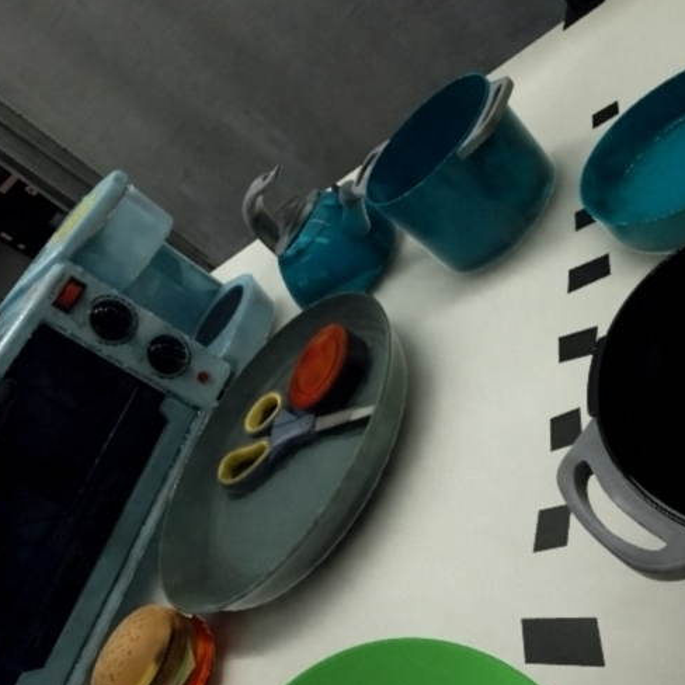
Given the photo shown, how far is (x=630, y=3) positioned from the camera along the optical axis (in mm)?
503

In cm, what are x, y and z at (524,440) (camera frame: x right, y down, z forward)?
(9.3, 5.0, 33.2)

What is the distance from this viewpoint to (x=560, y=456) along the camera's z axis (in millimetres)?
307

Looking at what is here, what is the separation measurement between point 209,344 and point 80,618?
275 millimetres

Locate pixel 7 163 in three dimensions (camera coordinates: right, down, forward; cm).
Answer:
(-70.1, -37.8, 148.8)

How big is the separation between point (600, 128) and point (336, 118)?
0.740 metres

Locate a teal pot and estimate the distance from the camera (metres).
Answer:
(449, 208), 0.417 metres

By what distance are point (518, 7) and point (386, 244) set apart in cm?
51.1

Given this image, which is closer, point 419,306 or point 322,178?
point 419,306

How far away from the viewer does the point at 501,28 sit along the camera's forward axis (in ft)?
2.953

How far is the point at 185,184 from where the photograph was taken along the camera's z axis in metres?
1.357

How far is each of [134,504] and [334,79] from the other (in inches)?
29.65

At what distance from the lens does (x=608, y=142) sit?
37.7 centimetres

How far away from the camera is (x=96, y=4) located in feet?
3.560

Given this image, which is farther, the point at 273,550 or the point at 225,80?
the point at 225,80

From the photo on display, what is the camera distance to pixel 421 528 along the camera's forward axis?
35.6cm

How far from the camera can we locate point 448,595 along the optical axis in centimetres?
31.5

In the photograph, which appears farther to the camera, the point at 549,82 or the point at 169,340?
the point at 169,340
